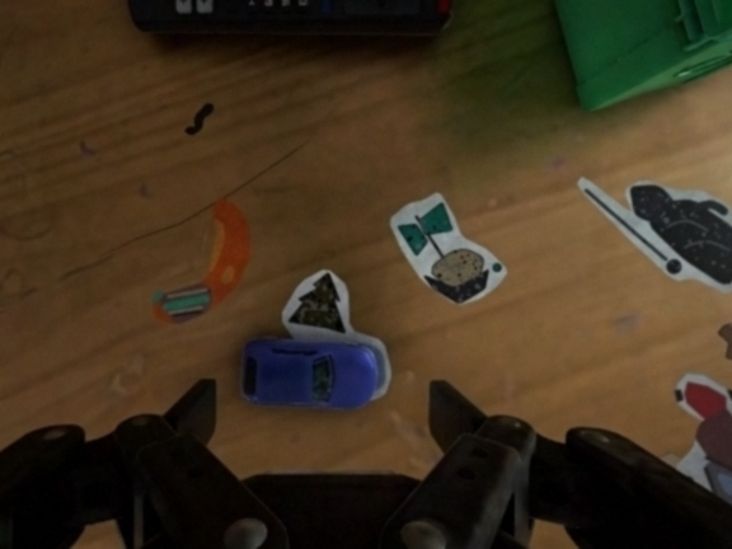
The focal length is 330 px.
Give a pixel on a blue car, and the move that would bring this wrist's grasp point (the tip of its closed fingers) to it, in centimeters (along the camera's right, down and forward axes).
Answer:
[275,376], offset (-2.4, -0.3, 0.3)

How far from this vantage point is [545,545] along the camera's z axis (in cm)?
18.9

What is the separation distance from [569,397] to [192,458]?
191 mm

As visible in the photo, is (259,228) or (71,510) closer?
(71,510)

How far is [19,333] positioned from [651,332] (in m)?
0.332

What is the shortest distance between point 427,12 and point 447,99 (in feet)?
0.129

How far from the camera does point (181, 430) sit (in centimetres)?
9.1

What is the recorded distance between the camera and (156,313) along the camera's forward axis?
0.528ft

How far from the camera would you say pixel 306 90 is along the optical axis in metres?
0.169

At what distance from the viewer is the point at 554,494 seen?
0.286 ft

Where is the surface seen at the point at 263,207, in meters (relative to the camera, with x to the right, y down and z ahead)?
(-0.055, -0.035, 0.167)

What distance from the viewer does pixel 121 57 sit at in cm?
15.7

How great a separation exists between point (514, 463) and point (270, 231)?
0.140 metres

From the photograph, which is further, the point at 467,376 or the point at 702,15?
the point at 467,376

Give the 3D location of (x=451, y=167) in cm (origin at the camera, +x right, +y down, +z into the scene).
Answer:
(4.2, -5.6, 17.9)

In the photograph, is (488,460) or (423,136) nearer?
(488,460)

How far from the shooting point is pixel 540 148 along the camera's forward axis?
0.185 metres

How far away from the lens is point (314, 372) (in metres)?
0.151
